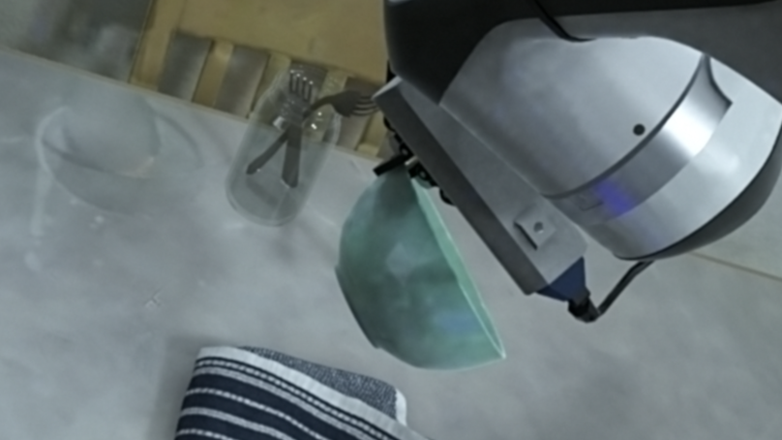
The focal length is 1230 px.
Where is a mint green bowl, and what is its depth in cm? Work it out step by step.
Position in the image: (399, 293)
Edges: (361, 193), (449, 371)
Apparent size = sqrt((449 - 361)**2 + (371 - 193)**2) = 199 px
Actual size ~ 12.9 cm
Depth = focal length * actual size / apparent size = 1230 * 12.9 / 199 = 79.7 cm
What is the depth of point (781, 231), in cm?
148.2
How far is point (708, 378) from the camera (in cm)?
119.1
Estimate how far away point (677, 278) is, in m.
1.28
